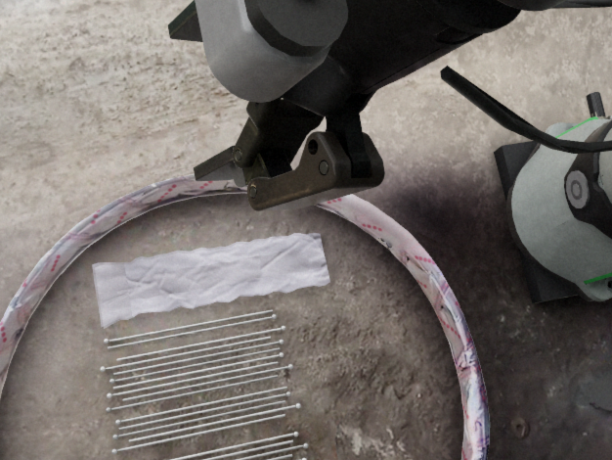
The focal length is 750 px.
Operator: how far away is the thin metal rod near [244, 322] from the point at [410, 70]
Use m. Answer in a sentence.
Robot: From the point at [410, 70] to the thin metal rod near [244, 322] it is 0.484 metres.
Operator: how far away is the point at [555, 273] from the point at [468, 347]
Use m. Answer in a sentence.
Robot: From the point at [468, 347] to the point at [555, 273] it is 0.127 metres.
Operator: how far away is the point at [307, 39] from the point at [474, 370]
Use m. Answer in a sentence.
Robot: From the point at [474, 370] to the point at [307, 39] it is 0.569 metres.
Operator: how far away is the point at [15, 302] from the point at [586, 234]
Use m. Answer in a sentence.
Robot: From the point at [586, 234] to the point at [15, 302] it is 0.511 metres.
Operator: Check: the point at [586, 234] nearer than 0.3 metres to camera? Answer yes or no.
Robot: no
Operator: distance from camera to the thin metal rod near [244, 322] (m)? Answer in a sentence.
Robot: Looking through the camera, the thin metal rod near [244, 322] is about 0.724 metres away.
Operator: In this image, which is closer: the point at [410, 70] or the point at [15, 302]? Answer in a sentence.
Robot: Of the point at [410, 70] and the point at [15, 302], the camera is closer to the point at [410, 70].
